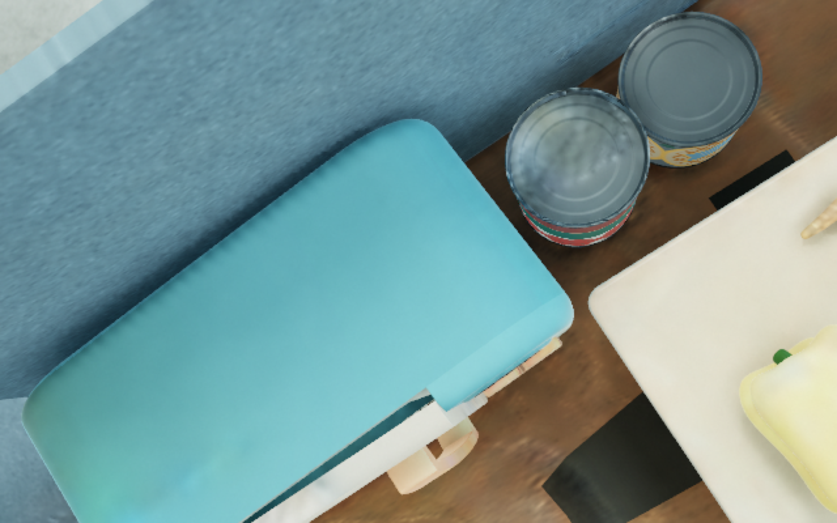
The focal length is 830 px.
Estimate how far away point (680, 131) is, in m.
0.39
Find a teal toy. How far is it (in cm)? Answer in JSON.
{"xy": [300, 412], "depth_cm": 31.1}
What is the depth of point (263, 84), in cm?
25.7
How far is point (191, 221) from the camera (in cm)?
32.1
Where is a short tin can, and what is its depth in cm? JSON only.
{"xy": [682, 71], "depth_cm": 39.3}
